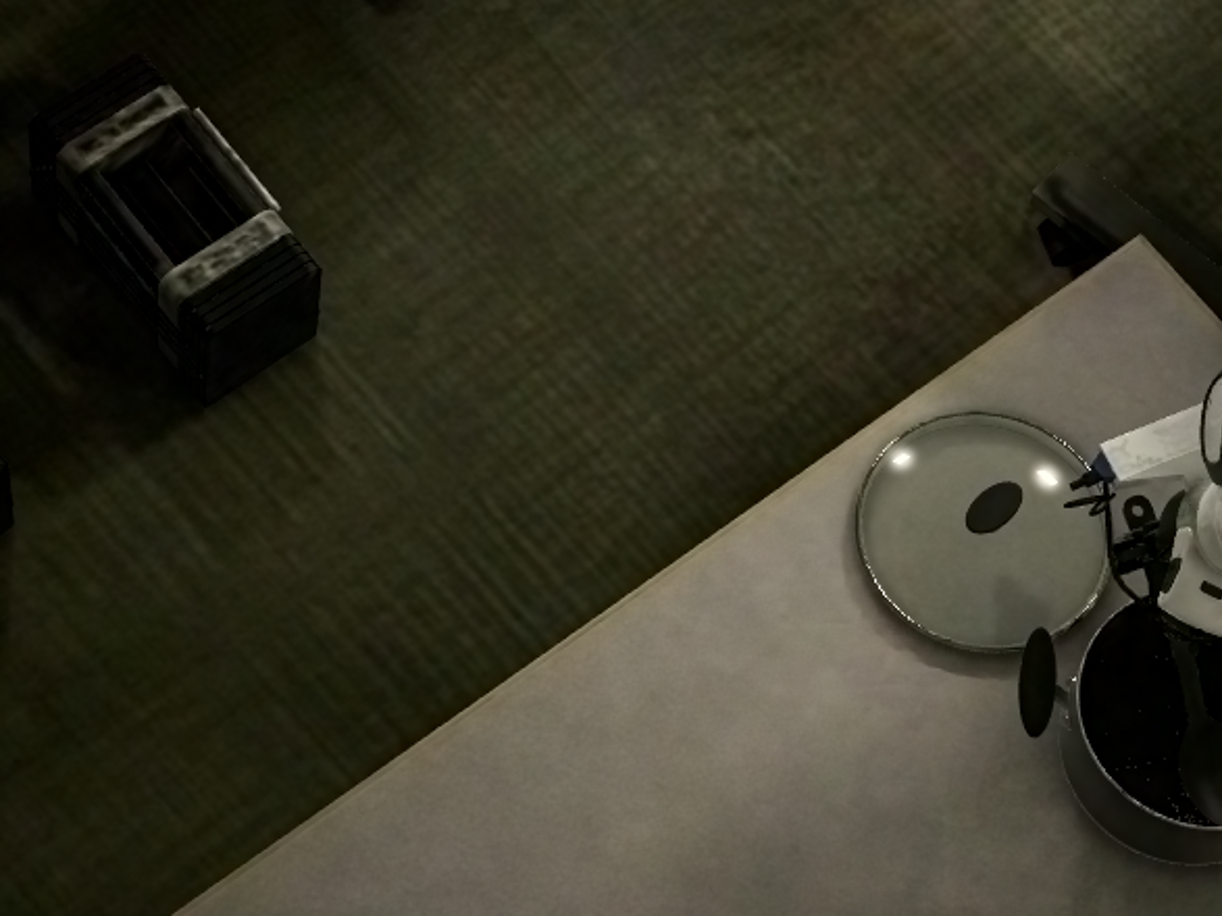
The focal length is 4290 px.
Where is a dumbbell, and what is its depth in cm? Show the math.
Pixel: (196, 275)
Edge pixels: (70, 93), (282, 357)
Apparent size = √((282 - 70)² + (357 - 93)²) = 339 px
Real size ≈ 33.6 cm
Distance from the camera = focal length · real size / apparent size = 4290 · 33.6 / 339 = 425.2 cm
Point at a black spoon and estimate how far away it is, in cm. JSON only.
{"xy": [1220, 787], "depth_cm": 371.8}
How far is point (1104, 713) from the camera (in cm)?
377.8
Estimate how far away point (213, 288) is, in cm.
417.6
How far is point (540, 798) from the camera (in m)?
3.679
